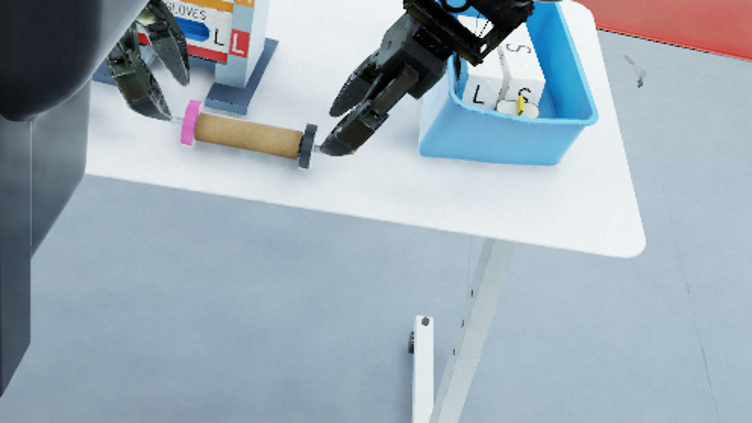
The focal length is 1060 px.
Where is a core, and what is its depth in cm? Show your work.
Pixel: (237, 135)
Edges: (195, 125), (298, 145)
Span in pixels = sqrt((298 - 195)^2 + (145 - 125)^2) = 105 px
Actual span ≈ 11.0 cm
Depth = focal length * actual span / span in pixels = 1060 * 11.0 / 105 = 111.0 cm
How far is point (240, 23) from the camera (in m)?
1.18
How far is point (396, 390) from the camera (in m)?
1.95
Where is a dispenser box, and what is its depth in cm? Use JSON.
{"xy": [244, 73], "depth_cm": 121.4}
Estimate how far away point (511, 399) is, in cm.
200.0
